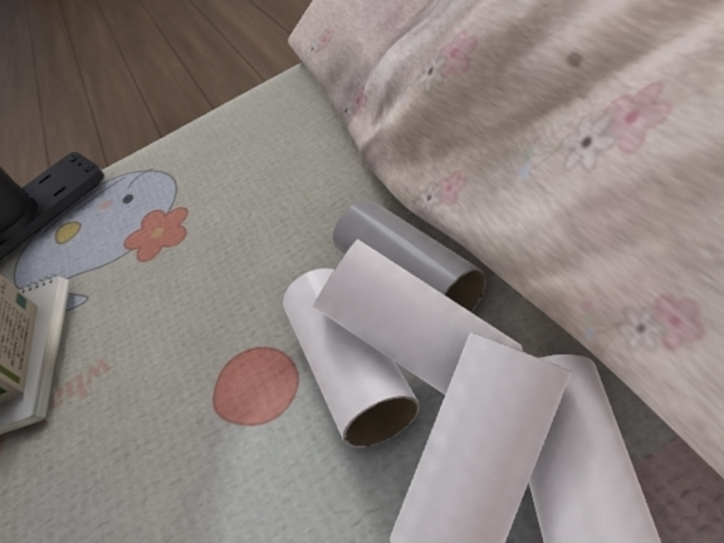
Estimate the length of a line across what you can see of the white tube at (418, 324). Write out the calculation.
True span ≈ 4.2 cm
Opposite edges: (395, 361), (439, 292)
Span in the image = √((439 - 395)² + (361 - 292)²) = 82 px
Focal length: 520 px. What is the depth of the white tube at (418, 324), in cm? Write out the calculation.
Distance = focal length · true span / span in the image = 520 · 4.2 / 82 = 26.6 cm
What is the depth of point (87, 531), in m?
0.300
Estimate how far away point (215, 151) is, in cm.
52.0
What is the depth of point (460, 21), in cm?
31.9
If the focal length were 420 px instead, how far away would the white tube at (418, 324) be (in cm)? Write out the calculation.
Distance = focal length · true span / span in the image = 420 · 4.2 / 82 = 21.5 cm
